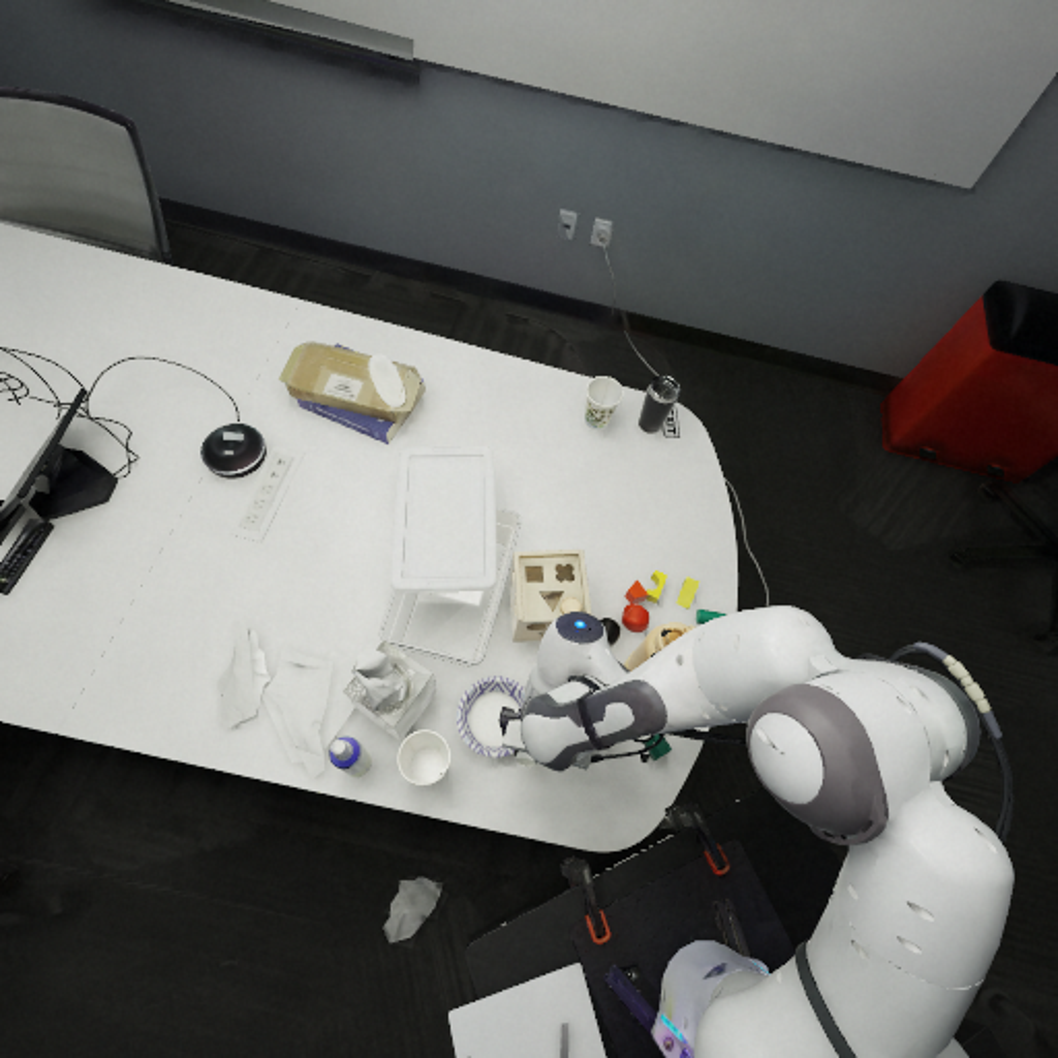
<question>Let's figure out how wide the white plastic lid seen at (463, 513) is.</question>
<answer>20 centimetres.</answer>
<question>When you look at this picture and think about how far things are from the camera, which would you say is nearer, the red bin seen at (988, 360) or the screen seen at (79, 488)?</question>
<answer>The screen.</answer>
